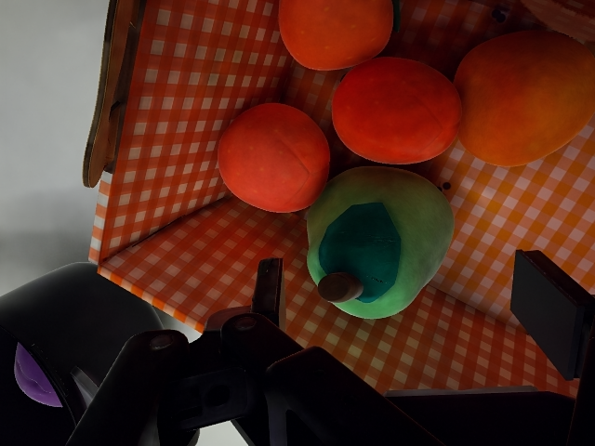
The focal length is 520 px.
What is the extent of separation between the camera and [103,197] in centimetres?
20.6

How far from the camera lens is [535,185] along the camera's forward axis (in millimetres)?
231

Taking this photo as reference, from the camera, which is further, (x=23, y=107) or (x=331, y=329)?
(x=23, y=107)

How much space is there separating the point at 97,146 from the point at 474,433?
0.447 feet

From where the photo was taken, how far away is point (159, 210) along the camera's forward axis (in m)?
0.233

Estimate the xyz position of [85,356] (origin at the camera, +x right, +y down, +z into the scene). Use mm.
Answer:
(-114, 72, 278)

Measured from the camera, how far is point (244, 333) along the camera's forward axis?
0.115 meters

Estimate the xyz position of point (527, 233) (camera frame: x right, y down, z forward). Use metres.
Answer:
(0.106, 0.005, 0.239)

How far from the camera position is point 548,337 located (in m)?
0.141

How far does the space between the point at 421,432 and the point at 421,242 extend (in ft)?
0.424

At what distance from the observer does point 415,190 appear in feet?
0.691

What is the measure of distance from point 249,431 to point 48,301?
214 mm

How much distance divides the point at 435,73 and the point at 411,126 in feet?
0.073

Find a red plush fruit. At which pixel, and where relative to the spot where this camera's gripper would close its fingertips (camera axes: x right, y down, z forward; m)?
(376, 111), offset (-0.002, -0.058, 0.023)

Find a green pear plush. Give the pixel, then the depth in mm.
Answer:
[372,217], 198 mm

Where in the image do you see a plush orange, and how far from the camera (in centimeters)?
(532, 84), 17.7 centimeters

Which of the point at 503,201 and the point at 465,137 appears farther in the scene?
the point at 503,201

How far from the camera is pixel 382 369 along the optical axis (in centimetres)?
21.4

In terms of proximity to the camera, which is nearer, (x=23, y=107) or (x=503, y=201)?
(x=503, y=201)

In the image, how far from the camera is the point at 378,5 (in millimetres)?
188
